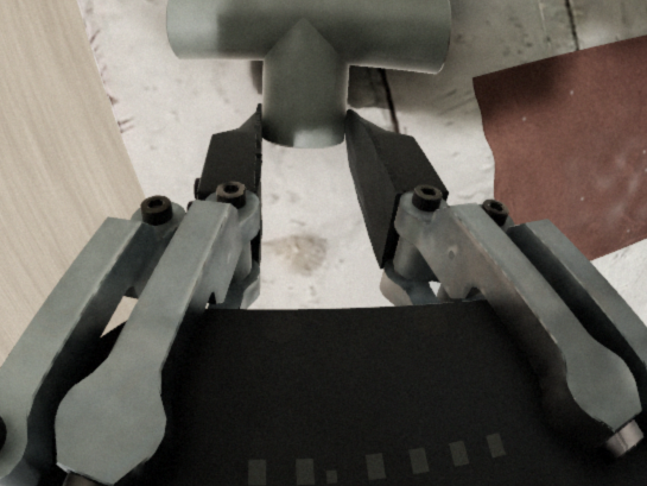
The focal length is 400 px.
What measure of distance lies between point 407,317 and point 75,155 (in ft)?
1.654

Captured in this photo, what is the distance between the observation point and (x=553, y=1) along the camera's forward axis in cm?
11.3

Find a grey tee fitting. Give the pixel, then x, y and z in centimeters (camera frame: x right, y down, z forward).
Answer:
[280,11], at (-1.0, -6.2, 9.4)

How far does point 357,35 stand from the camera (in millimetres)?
97

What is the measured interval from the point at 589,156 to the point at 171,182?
177mm

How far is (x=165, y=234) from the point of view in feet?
0.197

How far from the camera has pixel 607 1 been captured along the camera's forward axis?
0.109 m

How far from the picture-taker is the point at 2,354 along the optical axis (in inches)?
25.28

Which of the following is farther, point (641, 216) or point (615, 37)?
point (641, 216)

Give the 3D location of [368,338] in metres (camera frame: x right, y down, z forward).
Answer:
(0.006, 0.012, 0.048)

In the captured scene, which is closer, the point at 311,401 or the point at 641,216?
the point at 311,401

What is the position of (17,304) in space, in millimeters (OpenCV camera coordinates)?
(-544, 127, 559)

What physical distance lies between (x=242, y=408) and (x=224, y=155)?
59mm

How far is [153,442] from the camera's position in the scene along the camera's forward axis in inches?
1.15

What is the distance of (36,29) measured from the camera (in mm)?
343

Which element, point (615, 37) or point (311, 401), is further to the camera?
point (615, 37)

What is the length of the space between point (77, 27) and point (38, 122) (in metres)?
0.140

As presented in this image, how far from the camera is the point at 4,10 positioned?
327 mm
